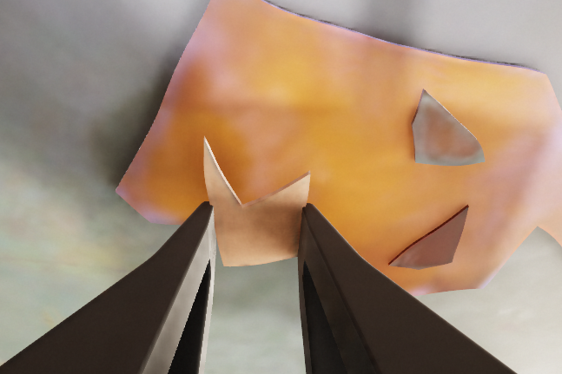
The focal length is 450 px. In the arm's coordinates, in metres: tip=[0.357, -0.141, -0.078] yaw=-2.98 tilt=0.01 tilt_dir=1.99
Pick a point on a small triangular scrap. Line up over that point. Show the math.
Small triangular scrap: pixel (444, 141)
Going straight down, the gripper lands at: (257, 185)
Error right in the image: about 0.049 m
Error up in the image: about 0.017 m
Image right, in the arm's axes = (cos(yaw), sin(yaw)) = (cos(-2.98), sin(-2.98)) = (-0.987, -0.161)
Image up, in the arm's axes = (-sin(yaw), cos(yaw)) = (0.161, -0.987)
Move = error right * image right + error up * image up = 0.049 * (-0.987, -0.161) + 0.017 * (0.161, -0.987) = (-0.046, -0.025) m
New position = tip + move = (0.357, -0.141) + (-0.046, -0.025) = (0.311, -0.166) m
Distance to move = sqrt((-0.046)^2 + (-0.025)^2) = 0.052 m
Already lined up (within 0.02 m)? 0.052 >= 0.02, so no
